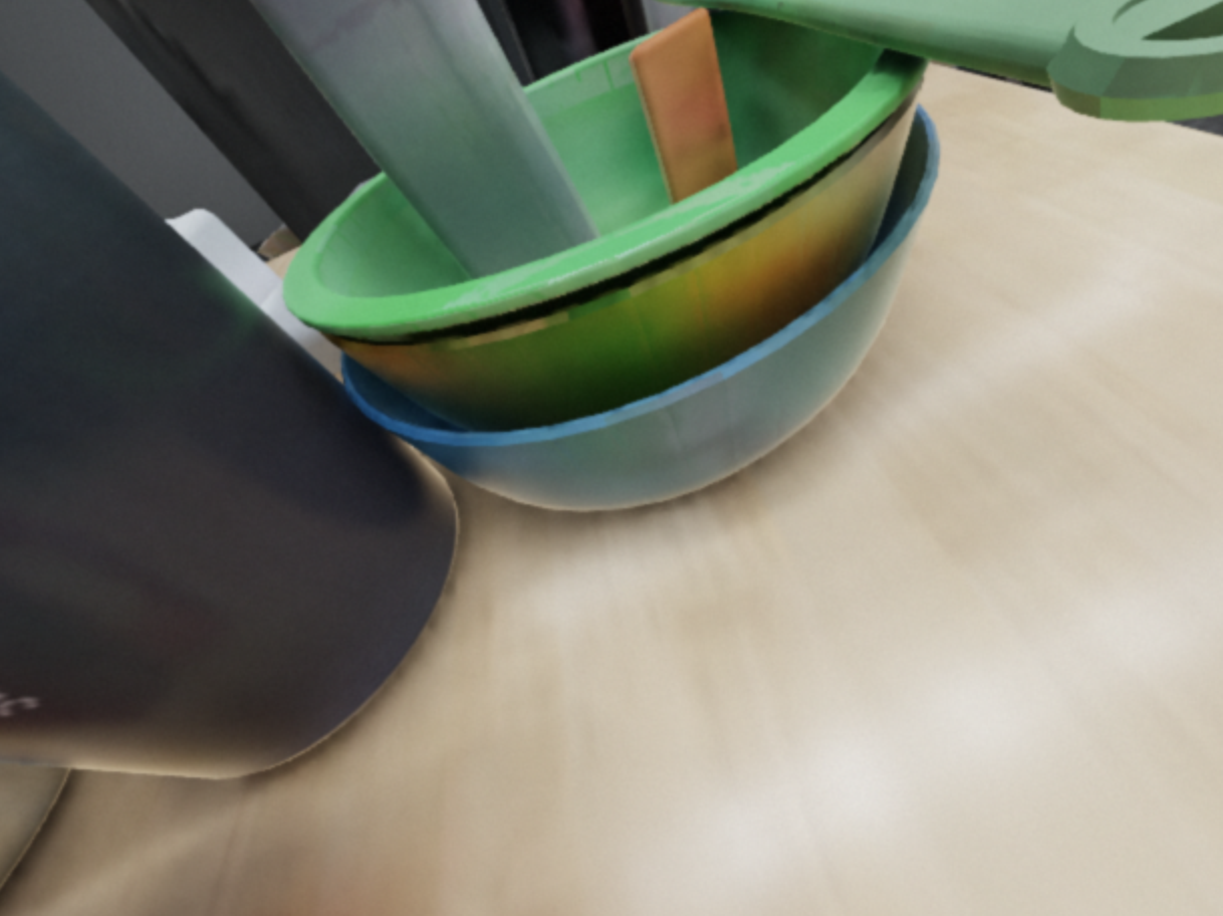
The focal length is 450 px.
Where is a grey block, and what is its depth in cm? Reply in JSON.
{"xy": [474, 163], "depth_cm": 10.3}
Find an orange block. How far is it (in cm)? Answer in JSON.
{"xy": [691, 79], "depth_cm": 10.7}
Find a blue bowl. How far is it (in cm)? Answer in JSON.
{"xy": [663, 438], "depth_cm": 7.7}
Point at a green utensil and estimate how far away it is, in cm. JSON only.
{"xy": [1001, 17], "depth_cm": 5.0}
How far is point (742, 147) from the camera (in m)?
0.140
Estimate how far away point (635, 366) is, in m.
0.074
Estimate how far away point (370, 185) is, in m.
0.130
